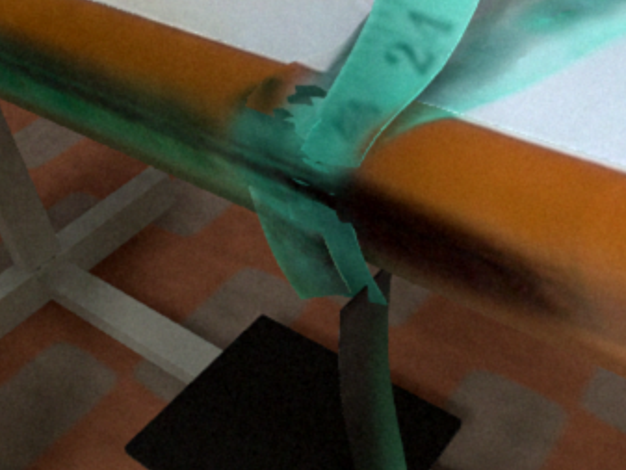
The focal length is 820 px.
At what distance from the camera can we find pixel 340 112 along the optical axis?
156mm

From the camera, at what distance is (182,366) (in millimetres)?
1032

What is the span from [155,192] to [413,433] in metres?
0.621

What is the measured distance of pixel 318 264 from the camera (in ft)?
0.570

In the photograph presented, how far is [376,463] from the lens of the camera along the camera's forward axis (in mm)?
214

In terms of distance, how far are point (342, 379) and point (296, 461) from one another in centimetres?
73.8

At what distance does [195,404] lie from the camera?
964 millimetres

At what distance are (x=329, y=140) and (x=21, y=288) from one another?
1101mm

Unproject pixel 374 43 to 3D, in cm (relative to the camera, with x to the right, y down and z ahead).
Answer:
(1.2, -3.7, 15.6)

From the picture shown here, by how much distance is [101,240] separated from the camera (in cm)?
125.9

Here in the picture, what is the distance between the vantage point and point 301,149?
161 mm

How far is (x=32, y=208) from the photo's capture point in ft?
3.754

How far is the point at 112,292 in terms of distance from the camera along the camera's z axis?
1147mm

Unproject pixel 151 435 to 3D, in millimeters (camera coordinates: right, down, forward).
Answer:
(-182, 226, 939)

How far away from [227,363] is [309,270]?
0.846 m

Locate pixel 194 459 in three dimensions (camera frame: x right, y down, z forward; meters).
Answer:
(-0.130, 0.246, 0.908)
